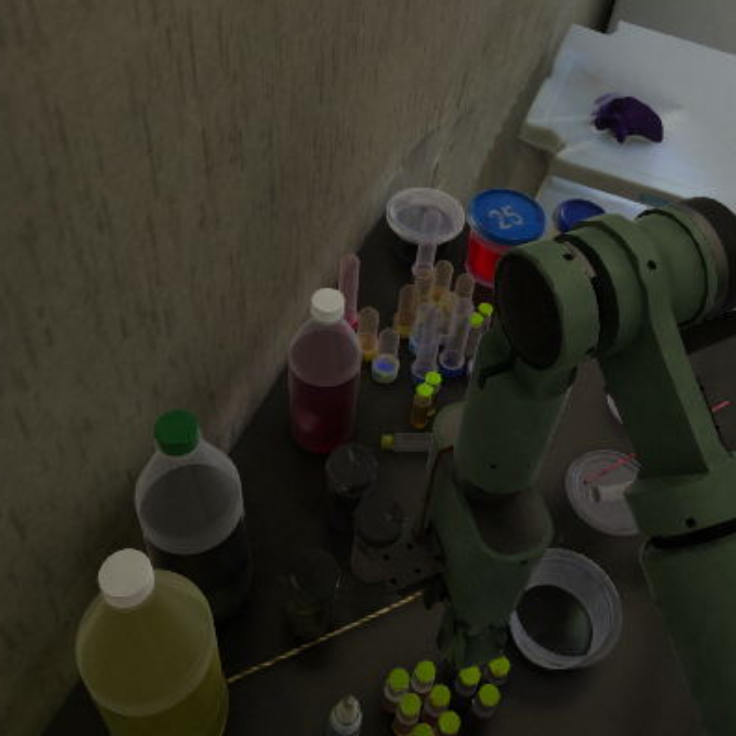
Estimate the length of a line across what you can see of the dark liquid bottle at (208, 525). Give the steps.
Real size ≈ 7.5 cm
Edge pixels: (145, 538), (244, 518)
Size in the image = √((244 − 145)² + (538 − 518)²) = 101 px
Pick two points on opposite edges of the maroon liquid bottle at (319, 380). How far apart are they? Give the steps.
Real size ≈ 6.5 cm
Edge pixels: (289, 380), (358, 380)
Size in the image = 358 − 289 = 69 px
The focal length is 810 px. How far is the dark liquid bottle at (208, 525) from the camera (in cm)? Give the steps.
Depth = focal length × real size / size in the image = 810 × 7.5 / 101 = 60.1 cm
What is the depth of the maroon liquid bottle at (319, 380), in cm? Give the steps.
Depth = focal length × real size / size in the image = 810 × 6.5 / 69 = 76.3 cm
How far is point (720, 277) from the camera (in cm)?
34.8
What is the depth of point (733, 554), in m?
0.311
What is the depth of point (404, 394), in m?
0.918
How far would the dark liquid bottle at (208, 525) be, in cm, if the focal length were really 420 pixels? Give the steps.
Depth = focal length × real size / size in the image = 420 × 7.5 / 101 = 31.2 cm
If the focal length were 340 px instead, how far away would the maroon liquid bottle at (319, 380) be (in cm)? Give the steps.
Depth = focal length × real size / size in the image = 340 × 6.5 / 69 = 32.0 cm
